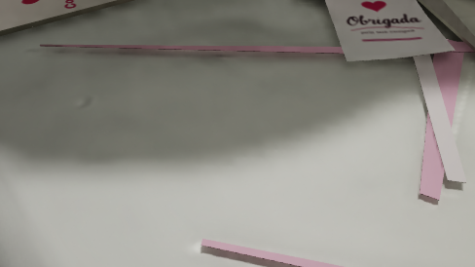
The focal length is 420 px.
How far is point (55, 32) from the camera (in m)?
0.200
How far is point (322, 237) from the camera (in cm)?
12.6
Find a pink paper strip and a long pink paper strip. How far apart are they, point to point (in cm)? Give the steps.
Pink paper strip: at (311, 264), depth ≈ 11.8 cm
Long pink paper strip: at (262, 48), depth ≈ 18.8 cm
Gap across the image ≈ 6.9 cm
Depth gap = 18.8 − 11.8 = 7.0 cm
Total distance = √(gap across the image² + depth gap²) = √(6.9² + 7.0²) = 9.8 cm
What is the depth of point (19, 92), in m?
0.171
